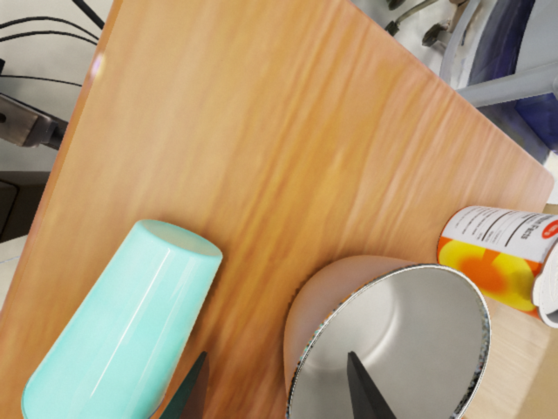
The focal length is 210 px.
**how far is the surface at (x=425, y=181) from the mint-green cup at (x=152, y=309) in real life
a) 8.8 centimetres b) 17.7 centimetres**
b

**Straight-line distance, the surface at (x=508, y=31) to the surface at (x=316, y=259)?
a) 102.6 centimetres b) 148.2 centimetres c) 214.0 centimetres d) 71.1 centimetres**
d

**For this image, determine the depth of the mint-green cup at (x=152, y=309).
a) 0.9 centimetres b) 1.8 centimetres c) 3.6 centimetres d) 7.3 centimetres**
d

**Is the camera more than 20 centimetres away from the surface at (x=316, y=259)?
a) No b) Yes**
a

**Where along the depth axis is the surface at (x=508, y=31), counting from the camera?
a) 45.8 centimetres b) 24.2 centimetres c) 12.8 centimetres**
a

